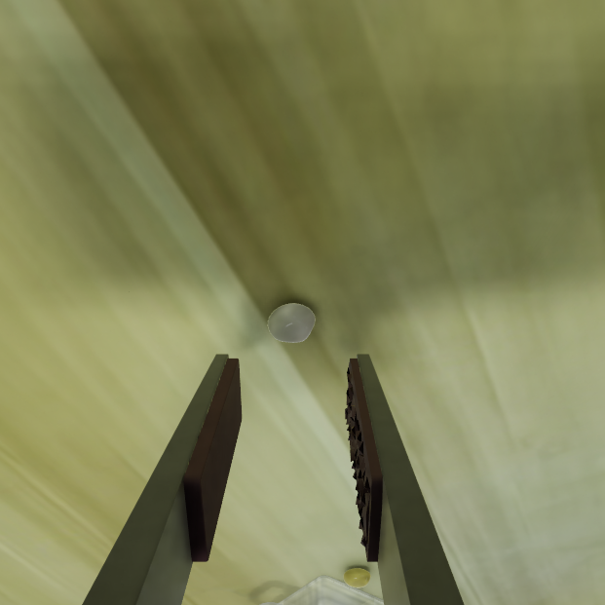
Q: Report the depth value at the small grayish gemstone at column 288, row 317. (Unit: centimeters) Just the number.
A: 15.8
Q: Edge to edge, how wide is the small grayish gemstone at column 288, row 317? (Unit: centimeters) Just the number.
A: 1.4
